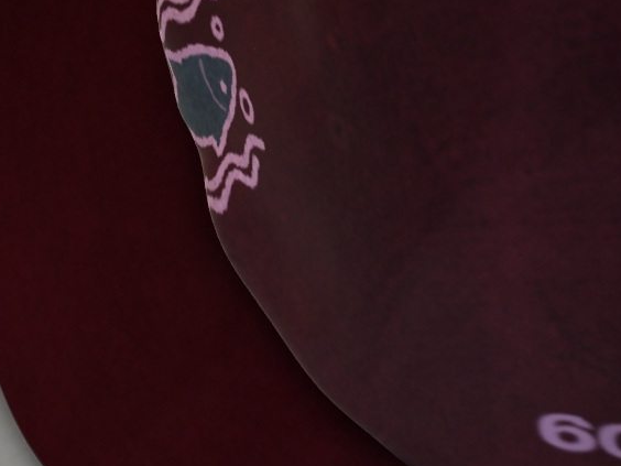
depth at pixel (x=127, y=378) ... 26 in
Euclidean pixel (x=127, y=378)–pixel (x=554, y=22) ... 7 in
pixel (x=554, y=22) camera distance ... 20 in
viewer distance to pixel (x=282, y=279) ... 24 in
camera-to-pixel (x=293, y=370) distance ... 25 in
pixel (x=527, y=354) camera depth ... 23 in
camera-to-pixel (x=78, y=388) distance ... 27 in
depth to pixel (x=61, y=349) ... 27 in
